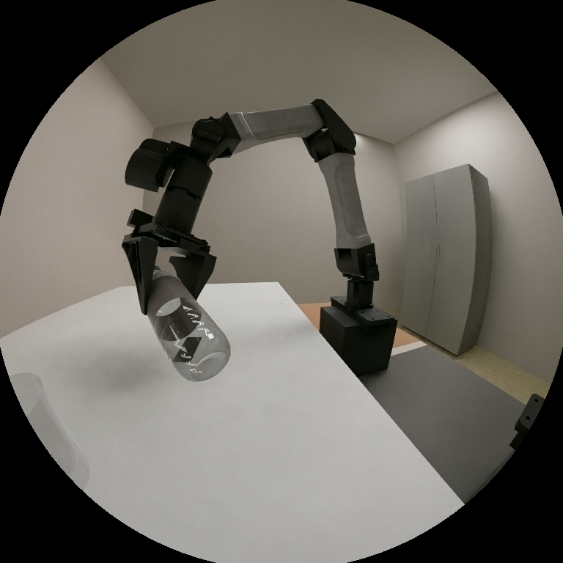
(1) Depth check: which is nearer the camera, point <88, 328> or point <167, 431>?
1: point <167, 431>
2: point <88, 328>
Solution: 1
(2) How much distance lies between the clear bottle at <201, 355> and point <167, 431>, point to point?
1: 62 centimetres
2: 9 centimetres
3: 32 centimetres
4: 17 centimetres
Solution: 2
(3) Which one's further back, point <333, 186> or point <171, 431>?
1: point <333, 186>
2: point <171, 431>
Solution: 1
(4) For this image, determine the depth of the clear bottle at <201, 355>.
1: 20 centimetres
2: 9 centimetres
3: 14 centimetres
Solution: 3
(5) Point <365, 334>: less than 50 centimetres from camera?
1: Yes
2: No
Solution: 1
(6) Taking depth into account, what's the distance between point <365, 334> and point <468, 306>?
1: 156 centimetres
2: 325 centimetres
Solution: 1
